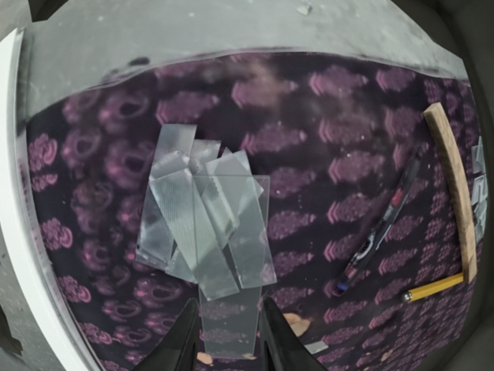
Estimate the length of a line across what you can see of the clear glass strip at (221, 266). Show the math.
True size ~ 2.7 cm
Endpoints: (196, 266), (263, 267)
Apparent size = sqrt((263 - 196)**2 + (267 - 266)**2) = 67 px
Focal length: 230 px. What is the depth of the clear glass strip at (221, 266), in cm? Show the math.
Distance from the camera = focal length * true size / apparent size = 230 * 2.7 / 67 = 9.3 cm
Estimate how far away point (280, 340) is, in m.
0.063
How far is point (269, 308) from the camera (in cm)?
8.3
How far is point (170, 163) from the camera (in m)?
0.143
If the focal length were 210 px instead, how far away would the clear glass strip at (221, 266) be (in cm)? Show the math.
Distance from the camera = focal length * true size / apparent size = 210 * 2.7 / 67 = 8.5 cm
